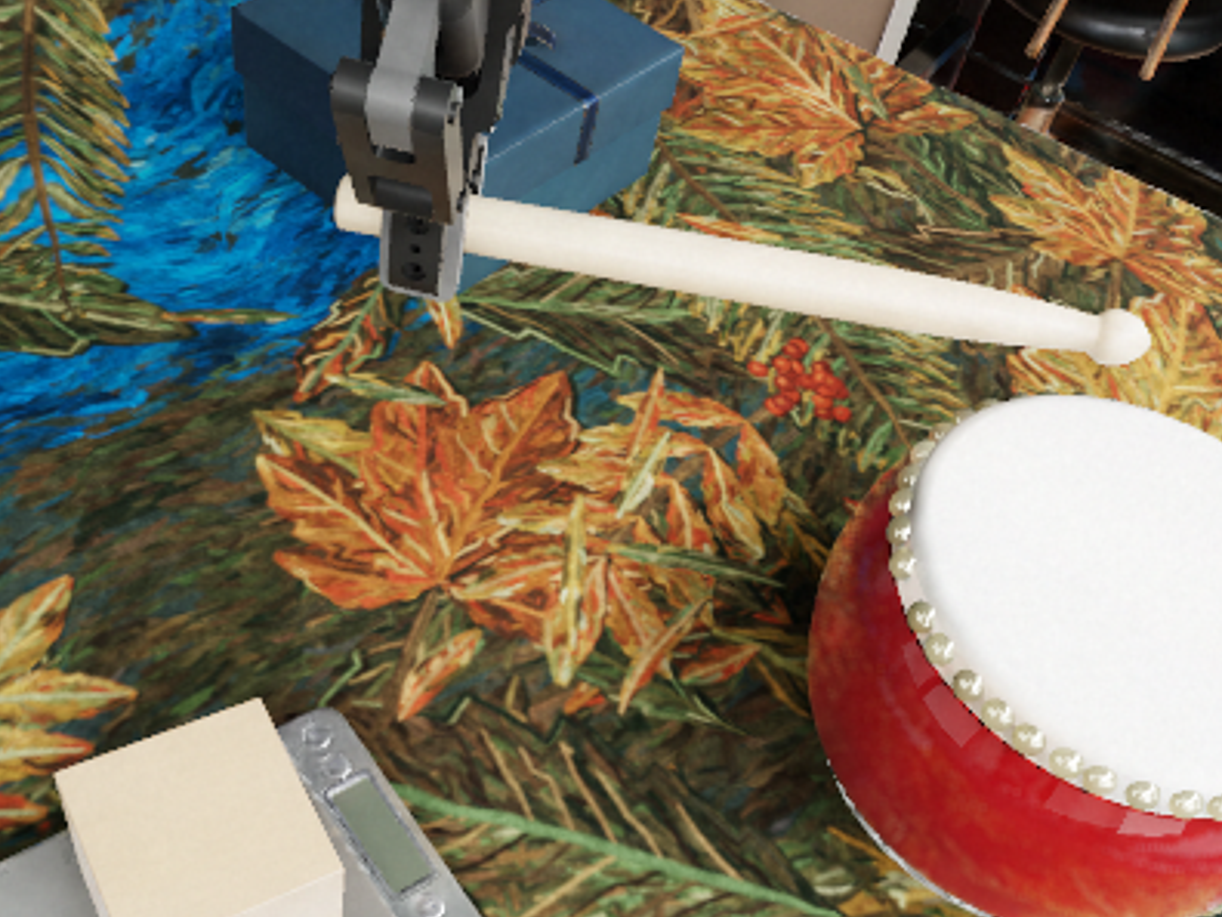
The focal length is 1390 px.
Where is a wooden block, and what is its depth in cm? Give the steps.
Position in the image: (223, 825)
Opposite edges: (95, 909), (320, 822)
Size in pixels = sqrt((320 - 95)^2 + (909 - 822)^2) = 241 px
Physical size: about 6.2 cm
Distance = focal length * physical size / size in pixels = 1390 * 6.2 / 241 = 35.8 cm
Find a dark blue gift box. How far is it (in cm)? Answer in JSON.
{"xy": [307, 155], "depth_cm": 65.3}
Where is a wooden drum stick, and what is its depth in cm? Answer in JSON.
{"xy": [927, 294], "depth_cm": 37.5}
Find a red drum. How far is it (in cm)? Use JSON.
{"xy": [1087, 739], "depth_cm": 40.2}
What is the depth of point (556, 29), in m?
0.654
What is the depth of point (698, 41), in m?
0.805
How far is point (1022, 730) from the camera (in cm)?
40.6
